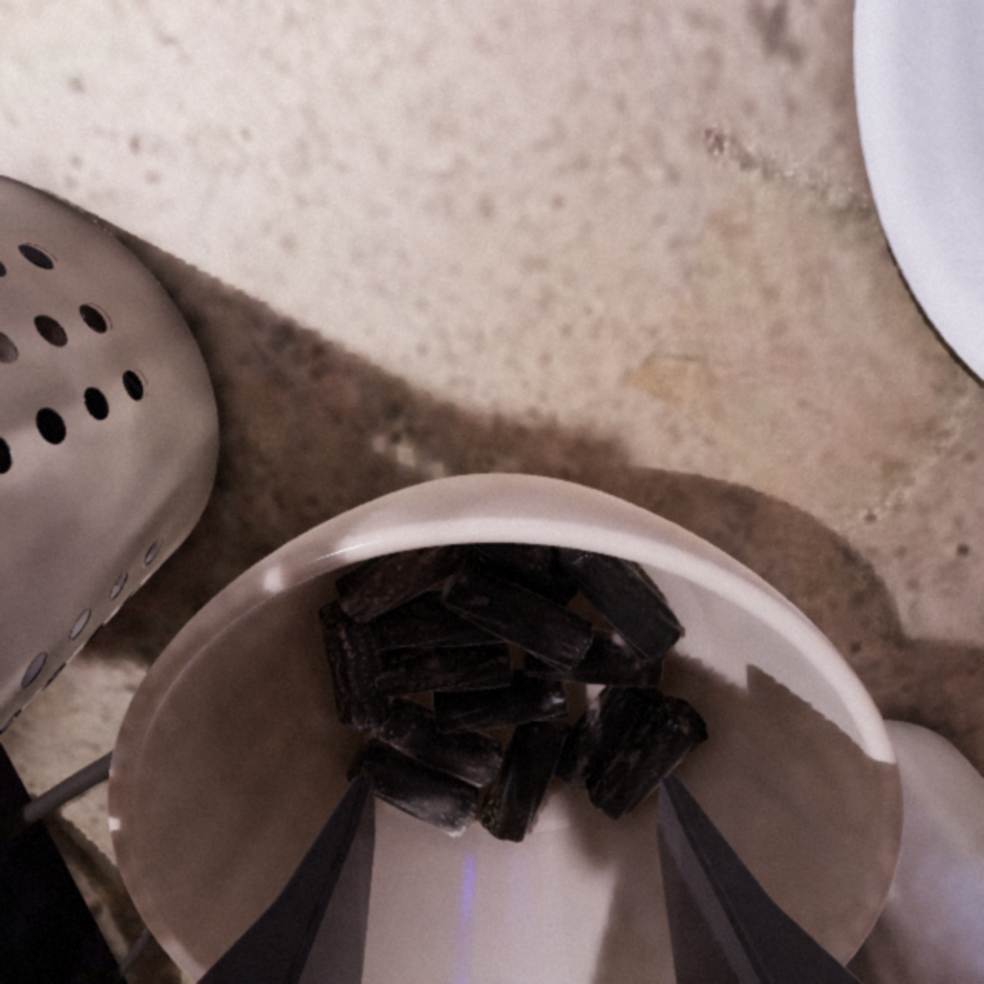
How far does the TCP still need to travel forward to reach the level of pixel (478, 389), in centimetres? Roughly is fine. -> Around 8 cm forward.
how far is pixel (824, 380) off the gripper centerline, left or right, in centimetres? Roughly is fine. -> Close to 8 cm to the right.
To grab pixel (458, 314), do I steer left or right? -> That's left.
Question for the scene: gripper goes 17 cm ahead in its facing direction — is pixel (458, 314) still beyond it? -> no
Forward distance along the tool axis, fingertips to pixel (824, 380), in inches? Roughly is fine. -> 3 in or so.
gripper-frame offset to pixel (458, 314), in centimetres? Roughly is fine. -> You'd move 1 cm to the left, 8 cm up and 8 cm forward.
